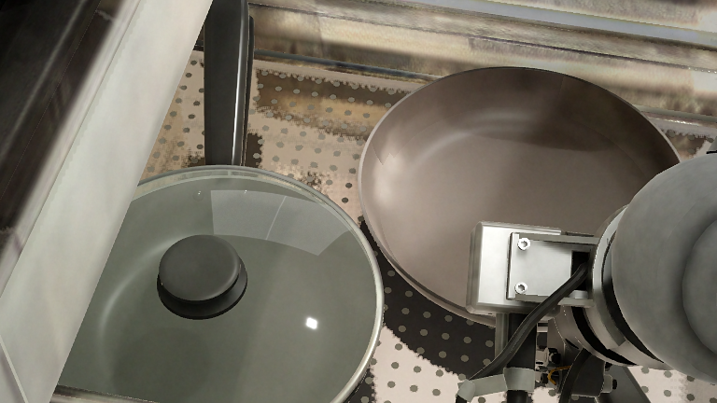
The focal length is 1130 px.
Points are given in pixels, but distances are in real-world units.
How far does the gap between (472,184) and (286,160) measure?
0.14 metres

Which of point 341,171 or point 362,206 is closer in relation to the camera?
point 362,206

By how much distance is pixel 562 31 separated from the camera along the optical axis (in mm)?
859

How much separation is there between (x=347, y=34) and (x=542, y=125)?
171 millimetres

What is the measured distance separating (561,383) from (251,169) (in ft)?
0.89

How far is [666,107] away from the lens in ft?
2.95

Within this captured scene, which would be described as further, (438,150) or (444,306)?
(438,150)

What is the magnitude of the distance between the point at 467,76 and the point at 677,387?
0.29 metres

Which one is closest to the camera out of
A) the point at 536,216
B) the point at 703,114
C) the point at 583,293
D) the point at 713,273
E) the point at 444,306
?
the point at 713,273

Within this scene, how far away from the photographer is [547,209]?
84.7cm

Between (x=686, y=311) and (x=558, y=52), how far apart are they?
0.47 metres

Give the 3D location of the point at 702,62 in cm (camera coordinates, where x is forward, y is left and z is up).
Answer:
(85.7, -26.0, 10.5)

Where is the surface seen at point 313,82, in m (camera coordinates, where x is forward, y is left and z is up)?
(0.929, 0.037, 0.098)

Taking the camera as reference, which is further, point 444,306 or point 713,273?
point 444,306

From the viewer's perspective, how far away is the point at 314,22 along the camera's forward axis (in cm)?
90.0

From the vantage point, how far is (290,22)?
0.91 metres

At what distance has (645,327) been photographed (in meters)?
0.45

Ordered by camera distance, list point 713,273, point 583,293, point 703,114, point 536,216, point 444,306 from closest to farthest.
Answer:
point 713,273 → point 583,293 → point 444,306 → point 536,216 → point 703,114

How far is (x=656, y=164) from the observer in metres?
0.85

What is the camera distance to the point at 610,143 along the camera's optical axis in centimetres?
87.9

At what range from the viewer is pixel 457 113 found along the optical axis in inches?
35.17

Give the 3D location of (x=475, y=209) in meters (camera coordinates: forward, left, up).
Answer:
(0.845, -0.087, -0.006)

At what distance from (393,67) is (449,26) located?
0.07 meters
